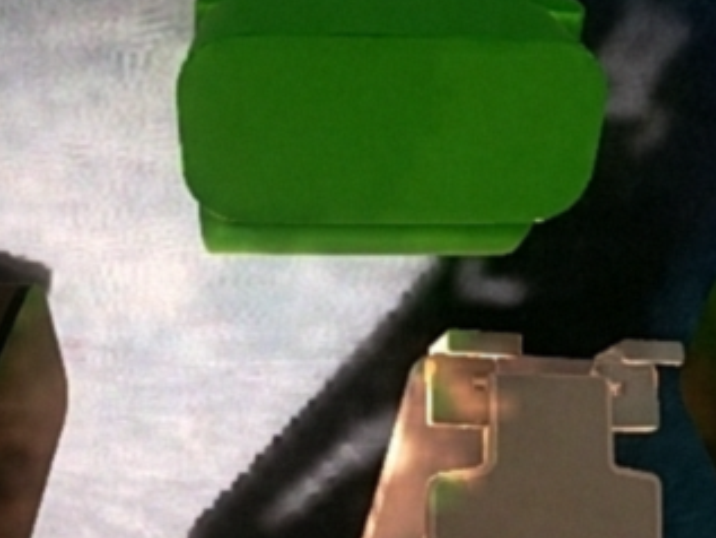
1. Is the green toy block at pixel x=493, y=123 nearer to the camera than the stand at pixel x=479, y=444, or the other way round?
the green toy block
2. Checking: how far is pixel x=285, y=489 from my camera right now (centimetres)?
24.0cm
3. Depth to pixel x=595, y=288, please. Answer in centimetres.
19.7cm
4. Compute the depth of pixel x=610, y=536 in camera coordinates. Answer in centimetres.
18.0cm
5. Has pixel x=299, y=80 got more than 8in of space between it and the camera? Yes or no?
no
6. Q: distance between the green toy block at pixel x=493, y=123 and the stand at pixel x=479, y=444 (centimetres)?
14.0cm
